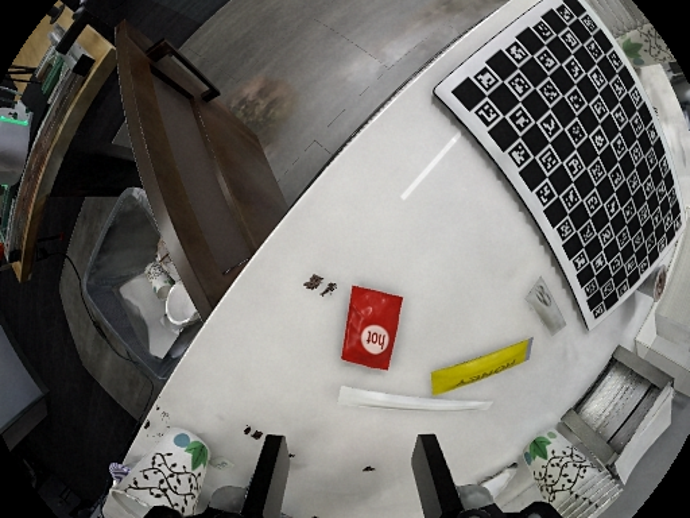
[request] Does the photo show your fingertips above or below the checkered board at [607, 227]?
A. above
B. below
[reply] B. below
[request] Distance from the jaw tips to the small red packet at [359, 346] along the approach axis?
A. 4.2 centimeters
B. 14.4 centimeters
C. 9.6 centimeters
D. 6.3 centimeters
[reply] C. 9.6 centimeters
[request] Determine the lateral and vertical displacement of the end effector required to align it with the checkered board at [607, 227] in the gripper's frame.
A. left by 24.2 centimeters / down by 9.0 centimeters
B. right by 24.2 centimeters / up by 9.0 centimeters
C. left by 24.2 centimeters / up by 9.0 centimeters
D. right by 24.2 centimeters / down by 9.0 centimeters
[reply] B. right by 24.2 centimeters / up by 9.0 centimeters
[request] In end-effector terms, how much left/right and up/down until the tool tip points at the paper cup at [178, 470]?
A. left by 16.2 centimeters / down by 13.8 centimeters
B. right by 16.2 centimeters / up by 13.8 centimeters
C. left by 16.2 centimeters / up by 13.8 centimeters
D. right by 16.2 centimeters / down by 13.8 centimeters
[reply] A. left by 16.2 centimeters / down by 13.8 centimeters
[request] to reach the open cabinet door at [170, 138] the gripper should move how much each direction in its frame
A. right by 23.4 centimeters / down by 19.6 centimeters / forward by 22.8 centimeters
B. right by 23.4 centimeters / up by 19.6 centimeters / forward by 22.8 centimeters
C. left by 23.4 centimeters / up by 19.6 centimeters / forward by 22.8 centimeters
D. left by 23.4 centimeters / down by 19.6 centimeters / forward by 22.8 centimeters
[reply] C. left by 23.4 centimeters / up by 19.6 centimeters / forward by 22.8 centimeters
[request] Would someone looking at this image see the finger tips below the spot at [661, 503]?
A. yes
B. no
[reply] B. no
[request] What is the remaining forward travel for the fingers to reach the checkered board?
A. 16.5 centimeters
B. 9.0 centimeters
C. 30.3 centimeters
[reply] B. 9.0 centimeters
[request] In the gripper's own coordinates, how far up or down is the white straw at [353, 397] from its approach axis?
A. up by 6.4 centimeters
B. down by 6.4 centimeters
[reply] B. down by 6.4 centimeters
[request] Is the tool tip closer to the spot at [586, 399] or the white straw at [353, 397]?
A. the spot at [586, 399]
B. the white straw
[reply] B. the white straw
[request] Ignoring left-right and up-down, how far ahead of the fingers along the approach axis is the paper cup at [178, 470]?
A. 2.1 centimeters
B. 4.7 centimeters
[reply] B. 4.7 centimeters
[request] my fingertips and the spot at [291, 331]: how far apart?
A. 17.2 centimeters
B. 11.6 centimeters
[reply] B. 11.6 centimeters
